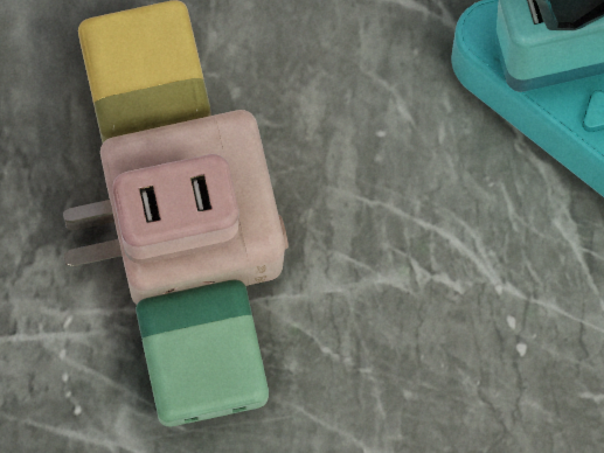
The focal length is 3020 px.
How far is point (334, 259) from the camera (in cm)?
114.2
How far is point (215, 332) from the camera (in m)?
1.10
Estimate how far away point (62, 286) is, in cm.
113.8
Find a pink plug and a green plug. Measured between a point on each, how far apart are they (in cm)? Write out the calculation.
Pink plug: pixel (173, 204), depth ≈ 103.8 cm
Green plug: pixel (203, 383), depth ≈ 109.7 cm
Offset across the image ≈ 6.6 cm
Depth offset = 109.7 - 103.8 = 5.9 cm
Straight-line distance = √(offset across the image² + depth offset²) = √(6.6² + 5.9²) = 8.9 cm
